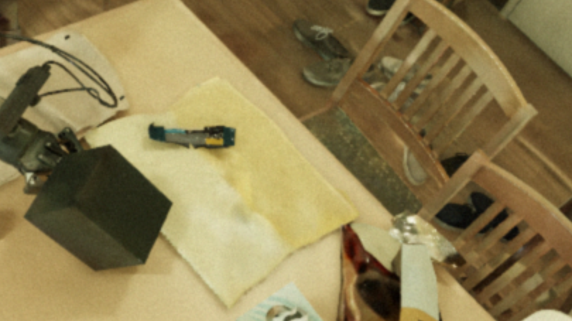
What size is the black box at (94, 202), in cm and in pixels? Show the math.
Physical size ≈ 19.0 cm
Opposite edges: (52, 170), (152, 245)
Apparent size = sqrt((152 - 52)^2 + (245 - 170)^2) = 125 px
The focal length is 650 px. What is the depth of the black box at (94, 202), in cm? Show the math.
Depth = focal length * physical size / apparent size = 650 * 19.0 / 125 = 98.8 cm
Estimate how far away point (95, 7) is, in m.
2.328
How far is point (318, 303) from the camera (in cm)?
117.4
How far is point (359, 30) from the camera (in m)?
2.847
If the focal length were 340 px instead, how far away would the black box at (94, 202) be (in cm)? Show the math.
Depth = focal length * physical size / apparent size = 340 * 19.0 / 125 = 51.7 cm
